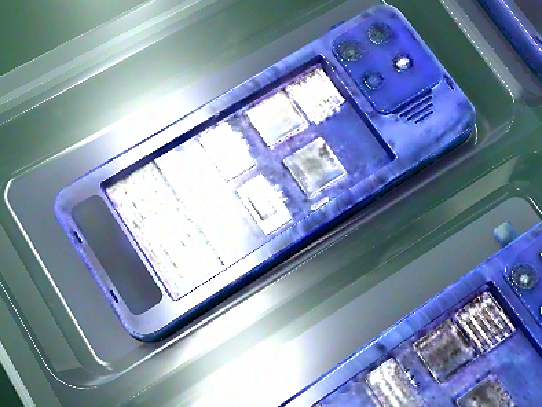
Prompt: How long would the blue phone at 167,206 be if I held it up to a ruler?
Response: I'd put the blue phone at 167,206 at 126 mm.

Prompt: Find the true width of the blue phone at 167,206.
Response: About 56 mm.

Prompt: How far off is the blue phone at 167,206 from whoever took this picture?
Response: Roughly 239 mm.

